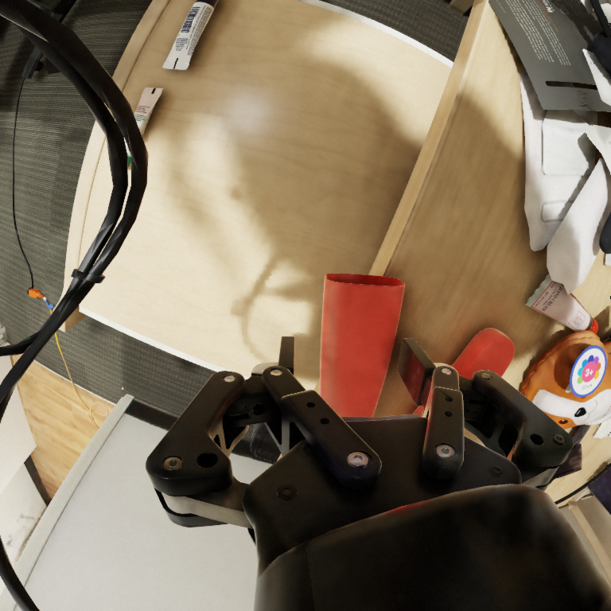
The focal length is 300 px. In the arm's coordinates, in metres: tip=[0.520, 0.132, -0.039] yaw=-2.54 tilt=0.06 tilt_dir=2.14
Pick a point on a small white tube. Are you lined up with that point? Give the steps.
Small white tube: pixel (152, 95)
Where the gripper would land: (346, 344)
Error right in the picture ≈ -0.154 m
Error up in the picture ≈ 0.170 m
Picture right, in the arm's axes = (cos(yaw), sin(yaw)) = (cos(-2.54), sin(-2.54)) = (-0.824, -0.566)
Picture up, in the arm's axes = (-sin(yaw), cos(yaw)) = (0.566, -0.824)
Move = error right × picture right + error up × picture up = -0.154 × (-0.824, -0.566) + 0.170 × (0.566, -0.824) = (0.223, -0.053) m
New position = tip + move = (0.520, 0.132) + (0.223, -0.053) = (0.743, 0.079) m
Distance to move = √(0.223² + (-0.053)²) = 0.229 m
Lined up (within 0.02 m)? 0.229 ≥ 0.02, so no
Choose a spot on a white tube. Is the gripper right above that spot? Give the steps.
White tube: pixel (195, 22)
Where the gripper would land: (346, 344)
Error right in the picture ≈ -0.120 m
Error up in the picture ≈ 0.230 m
Picture right, in the arm's axes = (cos(yaw), sin(yaw)) = (cos(-2.54), sin(-2.54)) = (-0.824, -0.566)
Picture up, in the arm's axes = (-sin(yaw), cos(yaw)) = (0.566, -0.824)
Move = error right × picture right + error up × picture up = -0.120 × (-0.824, -0.566) + 0.230 × (0.566, -0.824) = (0.229, -0.122) m
New position = tip + move = (0.520, 0.132) + (0.229, -0.122) = (0.749, 0.010) m
Distance to move = √(0.229² + (-0.122)²) = 0.259 m
Lined up (within 0.02 m)? 0.259 ≥ 0.02, so no
